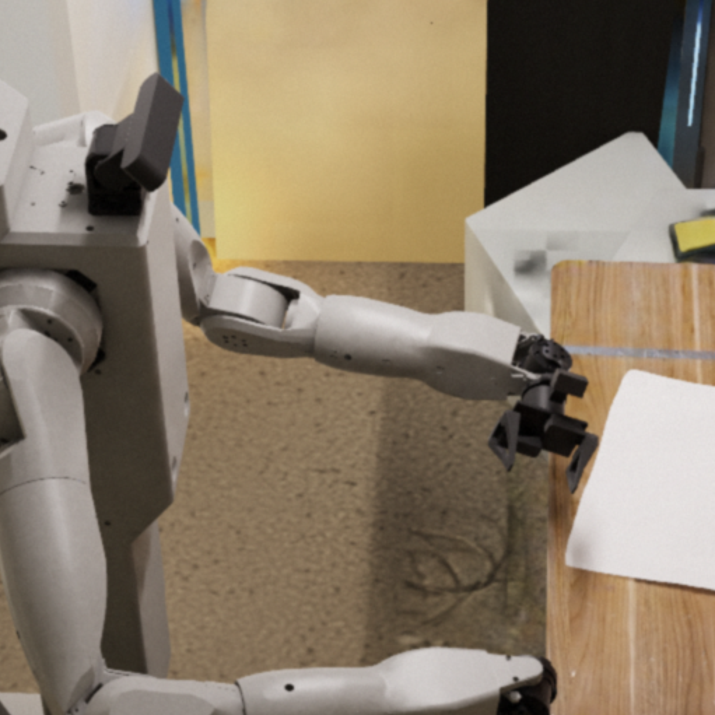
So how far away from us is the white cloth at (x=647, y=487) in this picture? (in centimetres) Format: JSON Answer: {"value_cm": 326}
The spot at pixel (x=329, y=712) is less than 100 centimetres from camera, true? Format: JSON Answer: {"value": false}
What is the distance between the camera and the spot at pixel (x=634, y=388)? (in centimetres) Format: JSON Answer: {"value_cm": 341}
